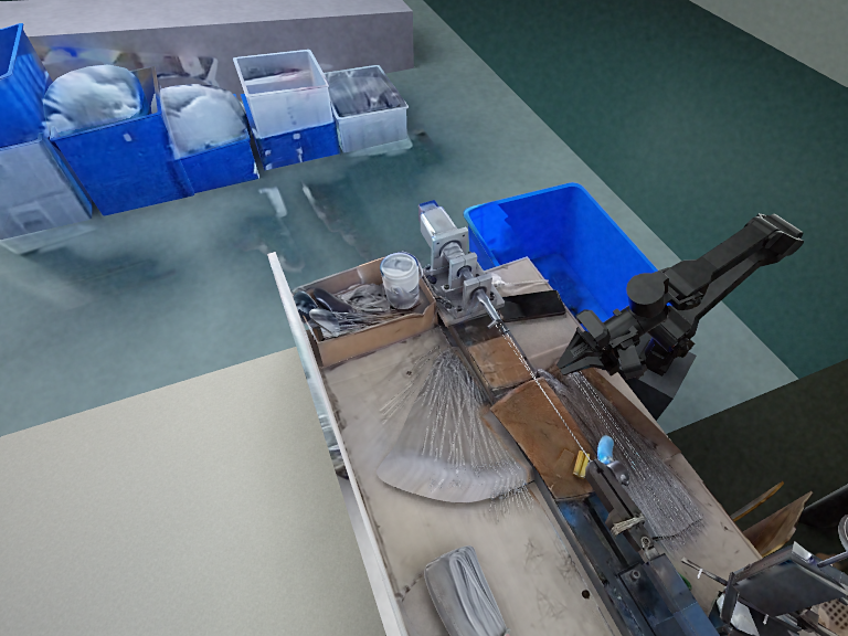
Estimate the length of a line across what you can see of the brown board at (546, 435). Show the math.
Actual span ≈ 23.7 cm
Edges: (513, 388), (588, 493)
Span in the image = sqrt((588 - 513)^2 + (493 - 388)^2) = 129 px
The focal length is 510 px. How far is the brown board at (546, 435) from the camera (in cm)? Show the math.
Distance = focal length * actual span / span in the image = 510 * 23.7 / 129 = 93.7 cm
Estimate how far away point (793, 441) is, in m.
1.751
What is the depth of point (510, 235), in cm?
179.1
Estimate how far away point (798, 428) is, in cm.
177.9
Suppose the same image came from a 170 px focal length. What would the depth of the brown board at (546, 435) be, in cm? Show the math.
Distance = focal length * actual span / span in the image = 170 * 23.7 / 129 = 31.2 cm
